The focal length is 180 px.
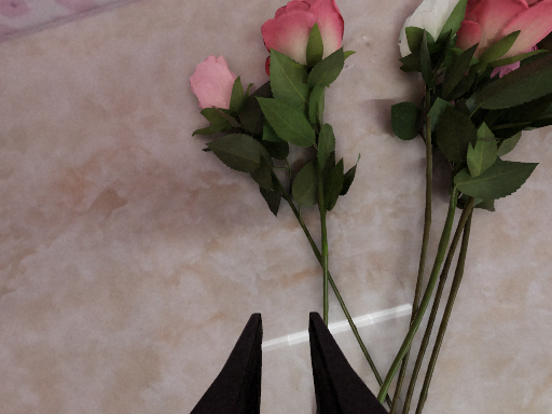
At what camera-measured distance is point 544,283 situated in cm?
17.2

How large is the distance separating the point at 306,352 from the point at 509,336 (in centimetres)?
19.4

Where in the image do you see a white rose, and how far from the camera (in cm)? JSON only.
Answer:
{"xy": [440, 30], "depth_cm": 15.9}

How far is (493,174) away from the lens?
0.476 ft

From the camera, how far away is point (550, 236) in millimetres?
175

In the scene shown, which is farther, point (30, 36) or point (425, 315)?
point (30, 36)

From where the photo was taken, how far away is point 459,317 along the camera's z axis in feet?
0.569

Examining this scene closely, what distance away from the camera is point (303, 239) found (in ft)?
0.602

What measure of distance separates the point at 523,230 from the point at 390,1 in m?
0.276

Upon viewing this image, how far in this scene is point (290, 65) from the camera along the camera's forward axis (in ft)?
0.491

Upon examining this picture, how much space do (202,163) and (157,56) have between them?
13.5 cm

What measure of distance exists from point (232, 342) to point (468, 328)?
23.1 cm

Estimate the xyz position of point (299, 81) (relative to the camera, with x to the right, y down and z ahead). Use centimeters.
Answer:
(2.0, -10.9, 15.5)

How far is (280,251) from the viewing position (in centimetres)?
18.4

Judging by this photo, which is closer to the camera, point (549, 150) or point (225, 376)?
point (225, 376)

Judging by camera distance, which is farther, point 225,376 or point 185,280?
point 185,280

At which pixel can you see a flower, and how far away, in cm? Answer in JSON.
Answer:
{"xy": [482, 205], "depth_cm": 17.1}

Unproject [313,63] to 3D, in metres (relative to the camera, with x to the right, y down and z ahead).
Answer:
(0.031, -0.121, 0.150)

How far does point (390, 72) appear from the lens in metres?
0.191

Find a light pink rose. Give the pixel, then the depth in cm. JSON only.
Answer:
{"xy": [234, 153], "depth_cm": 16.0}
